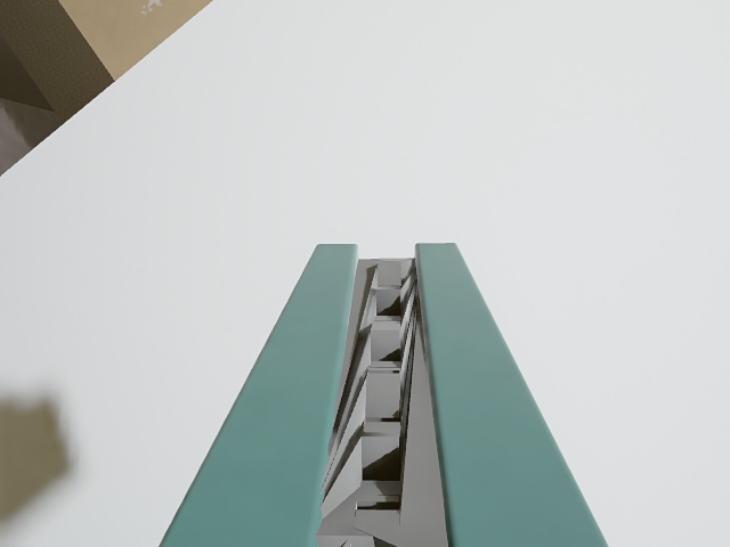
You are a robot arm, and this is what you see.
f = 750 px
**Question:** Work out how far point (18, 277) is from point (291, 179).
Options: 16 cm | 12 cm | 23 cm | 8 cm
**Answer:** 8 cm

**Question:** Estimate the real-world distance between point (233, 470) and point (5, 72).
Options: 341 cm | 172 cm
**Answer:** 172 cm

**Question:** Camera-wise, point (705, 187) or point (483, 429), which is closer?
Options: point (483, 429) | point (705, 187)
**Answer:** point (483, 429)

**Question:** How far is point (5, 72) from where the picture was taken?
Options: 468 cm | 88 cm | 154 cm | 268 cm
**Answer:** 154 cm

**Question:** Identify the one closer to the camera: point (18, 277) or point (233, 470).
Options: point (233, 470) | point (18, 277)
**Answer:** point (233, 470)

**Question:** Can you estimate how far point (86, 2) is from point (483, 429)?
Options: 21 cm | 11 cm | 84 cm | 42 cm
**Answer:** 84 cm

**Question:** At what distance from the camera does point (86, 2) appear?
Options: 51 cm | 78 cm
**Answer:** 78 cm

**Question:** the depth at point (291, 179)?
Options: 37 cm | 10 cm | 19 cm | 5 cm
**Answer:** 19 cm

